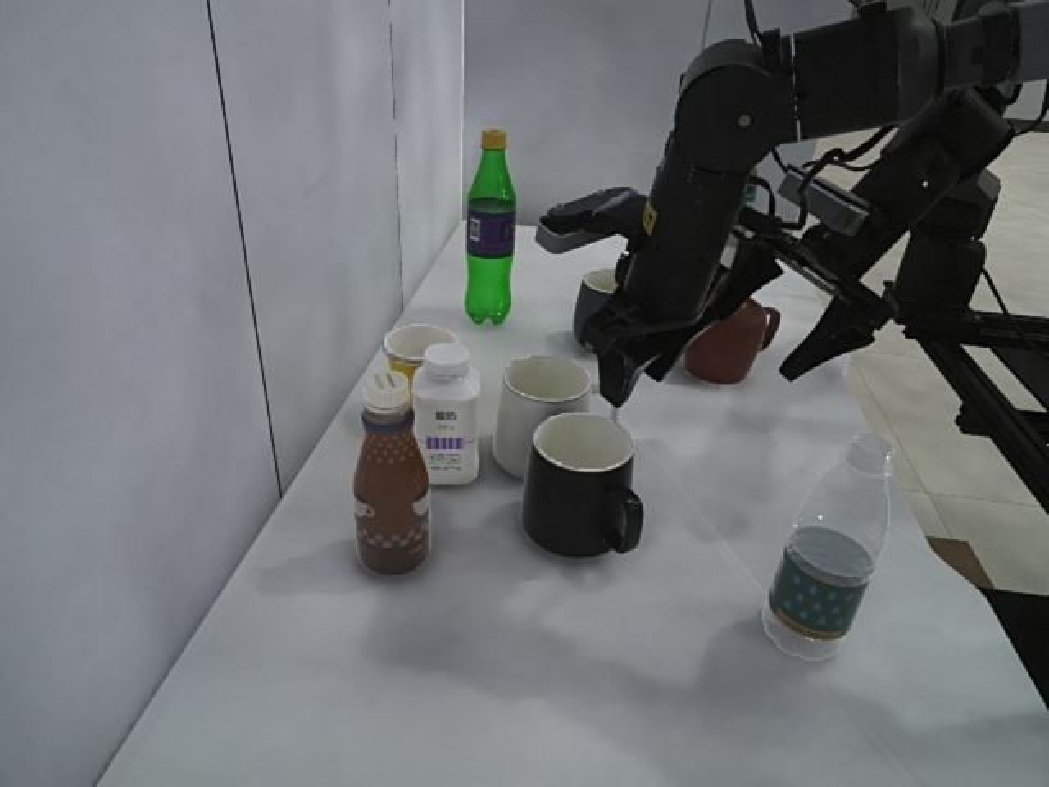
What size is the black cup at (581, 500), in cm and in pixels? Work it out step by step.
Physical span: about 12.2 cm
Edges: (581, 413), (581, 559)
Apparent span = 559 - 413 = 146 px
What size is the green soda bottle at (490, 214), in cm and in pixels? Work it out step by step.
Physical span: about 20.9 cm
Edges: (489, 319), (492, 149)
Apparent span = sqrt((492 - 489)^2 + (319 - 149)^2) = 170 px
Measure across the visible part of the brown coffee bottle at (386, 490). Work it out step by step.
Physical span: about 5.6 cm
Edges: (352, 490), (429, 490)
Apparent span = 429 - 352 = 77 px
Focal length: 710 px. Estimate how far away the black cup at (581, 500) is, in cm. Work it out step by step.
Depth = focal length * physical span / apparent span = 710 * 12.2 / 146 = 59.3 cm
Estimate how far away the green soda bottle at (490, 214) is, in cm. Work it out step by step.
Depth = focal length * physical span / apparent span = 710 * 20.9 / 170 = 87.3 cm
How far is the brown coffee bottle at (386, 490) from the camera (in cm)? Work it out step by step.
Depth = focal length * physical span / apparent span = 710 * 5.6 / 77 = 51.6 cm
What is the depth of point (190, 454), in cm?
48.1
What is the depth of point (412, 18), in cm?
87.8
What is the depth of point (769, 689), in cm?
49.4
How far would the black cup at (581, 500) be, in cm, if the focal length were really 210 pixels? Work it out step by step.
Depth = focal length * physical span / apparent span = 210 * 12.2 / 146 = 17.5 cm
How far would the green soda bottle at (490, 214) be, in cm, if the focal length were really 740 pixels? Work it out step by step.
Depth = focal length * physical span / apparent span = 740 * 20.9 / 170 = 91.0 cm
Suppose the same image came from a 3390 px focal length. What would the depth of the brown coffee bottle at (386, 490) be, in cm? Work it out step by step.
Depth = focal length * physical span / apparent span = 3390 * 5.6 / 77 = 246.5 cm
